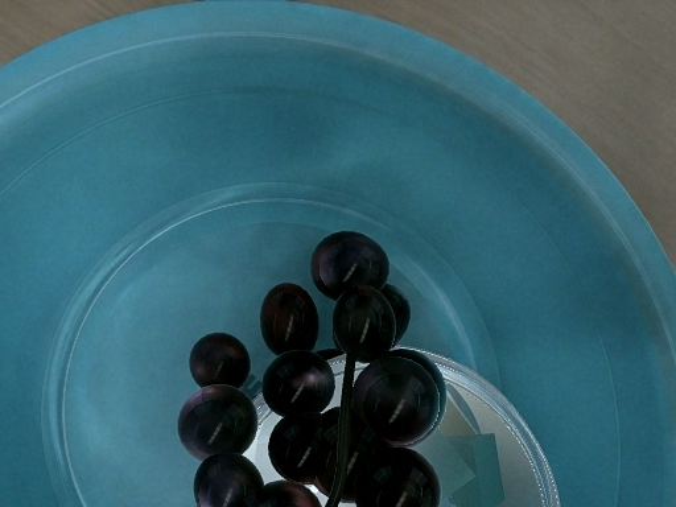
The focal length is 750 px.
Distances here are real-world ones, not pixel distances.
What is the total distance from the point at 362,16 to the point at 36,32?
0.140 meters

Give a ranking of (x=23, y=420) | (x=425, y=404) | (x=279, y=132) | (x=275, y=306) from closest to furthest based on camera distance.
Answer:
(x=425, y=404) → (x=275, y=306) → (x=279, y=132) → (x=23, y=420)

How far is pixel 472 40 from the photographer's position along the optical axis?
262mm

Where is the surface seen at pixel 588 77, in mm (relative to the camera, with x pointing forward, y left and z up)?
(262, -88, 62)

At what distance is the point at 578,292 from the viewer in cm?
20.0

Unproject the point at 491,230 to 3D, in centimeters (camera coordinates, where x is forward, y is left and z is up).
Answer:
(21.8, -4.5, 0.7)

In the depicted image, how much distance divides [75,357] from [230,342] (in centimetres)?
8.1

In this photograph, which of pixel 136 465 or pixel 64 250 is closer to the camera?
pixel 64 250

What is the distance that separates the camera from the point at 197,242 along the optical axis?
256mm

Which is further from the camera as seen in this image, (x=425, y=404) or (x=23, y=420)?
(x=23, y=420)

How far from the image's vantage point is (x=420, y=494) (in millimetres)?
158

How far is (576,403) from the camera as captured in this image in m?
0.215

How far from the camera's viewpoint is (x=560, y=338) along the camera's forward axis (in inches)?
8.49

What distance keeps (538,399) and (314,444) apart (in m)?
0.091

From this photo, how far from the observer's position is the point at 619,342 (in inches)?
7.52

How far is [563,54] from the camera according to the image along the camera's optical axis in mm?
262

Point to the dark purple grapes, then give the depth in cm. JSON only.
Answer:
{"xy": [375, 441], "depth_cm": 17.2}

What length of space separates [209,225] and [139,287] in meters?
0.032
